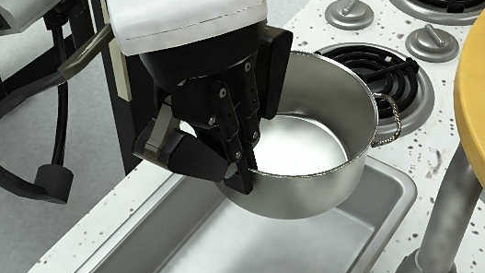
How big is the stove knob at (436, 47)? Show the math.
True span ≈ 5.2 cm
Endpoints: (408, 34), (456, 56)
Span in the image = √((456 − 408)² + (56 − 34)²) = 53 px
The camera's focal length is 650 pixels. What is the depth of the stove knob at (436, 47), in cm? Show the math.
Distance = focal length × true span / span in the image = 650 × 5.2 / 53 = 63.8 cm
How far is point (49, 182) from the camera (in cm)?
35.9
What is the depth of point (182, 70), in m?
0.343
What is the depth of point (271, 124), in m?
0.542
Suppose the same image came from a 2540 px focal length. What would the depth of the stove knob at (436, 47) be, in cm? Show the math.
Distance = focal length × true span / span in the image = 2540 × 5.2 / 53 = 249.2 cm
